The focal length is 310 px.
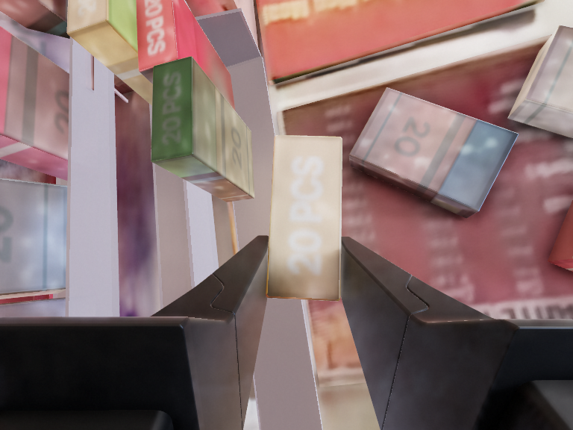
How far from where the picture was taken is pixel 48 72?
161mm

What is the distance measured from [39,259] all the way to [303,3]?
26.8cm

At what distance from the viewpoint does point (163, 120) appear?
0.152 meters

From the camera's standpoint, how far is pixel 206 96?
16.6 centimetres

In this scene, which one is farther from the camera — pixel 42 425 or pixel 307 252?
pixel 307 252

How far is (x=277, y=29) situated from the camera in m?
0.263

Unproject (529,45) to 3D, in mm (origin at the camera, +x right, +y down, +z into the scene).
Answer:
(171, -119, 216)

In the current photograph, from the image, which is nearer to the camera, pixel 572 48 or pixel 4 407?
pixel 4 407

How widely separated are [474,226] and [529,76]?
0.107m

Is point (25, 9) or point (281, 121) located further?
point (281, 121)

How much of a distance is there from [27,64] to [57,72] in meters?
0.016

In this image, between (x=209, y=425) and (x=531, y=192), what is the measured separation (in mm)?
230

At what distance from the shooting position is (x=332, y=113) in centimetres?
24.0

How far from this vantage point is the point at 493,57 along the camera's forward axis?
220 millimetres

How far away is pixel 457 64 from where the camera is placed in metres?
0.225

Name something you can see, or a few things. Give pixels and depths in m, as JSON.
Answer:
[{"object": "small box", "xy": [434, 160], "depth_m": 0.192}, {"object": "green box", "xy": [216, 141], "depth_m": 0.172}]

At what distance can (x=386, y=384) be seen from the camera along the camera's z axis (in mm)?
71

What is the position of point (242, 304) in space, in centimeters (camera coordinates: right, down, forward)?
(-0.9, 1.9, 6.5)
